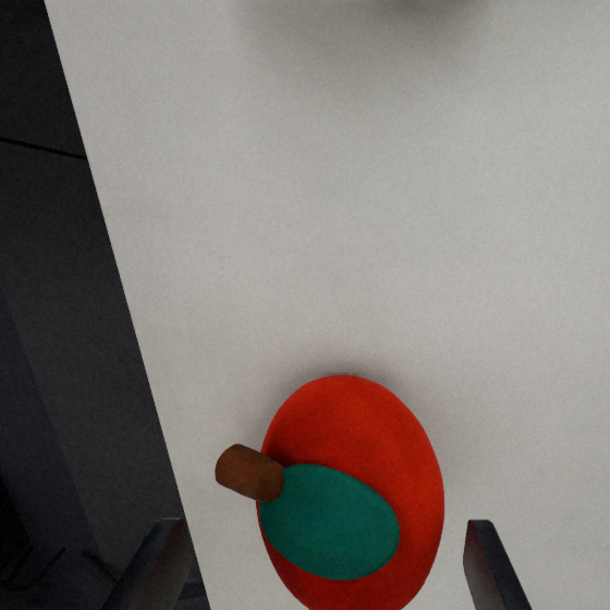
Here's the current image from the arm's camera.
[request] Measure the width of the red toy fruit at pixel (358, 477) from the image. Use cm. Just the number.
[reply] 6.5
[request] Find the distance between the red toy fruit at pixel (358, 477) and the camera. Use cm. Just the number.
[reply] 9.3
